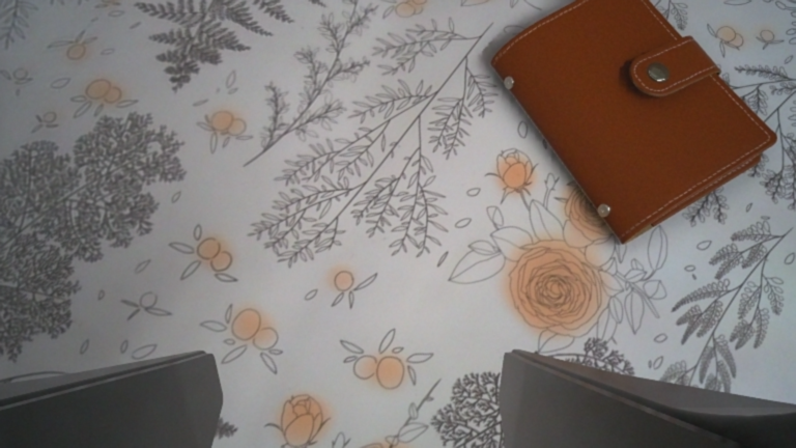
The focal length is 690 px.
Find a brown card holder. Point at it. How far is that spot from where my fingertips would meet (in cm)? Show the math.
Where the fingertips would meet: pixel (359, 372), depth ≈ 11.3 cm
Brown card holder: pixel (640, 171), depth ≈ 28.7 cm
Ahead = object depth − fingertip depth = 28.7 − 11.3 = 17.4 cm
Right of the fingertips ≈ 10.7 cm
Down from the fingertips ≈ -4.6 cm
Straight-line distance = √(ahead² + right² + down²) = √(17.4² + 10.7² + (-4.6)²) = 20.9 cm
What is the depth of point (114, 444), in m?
0.074
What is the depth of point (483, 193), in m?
0.303
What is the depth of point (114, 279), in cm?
28.3
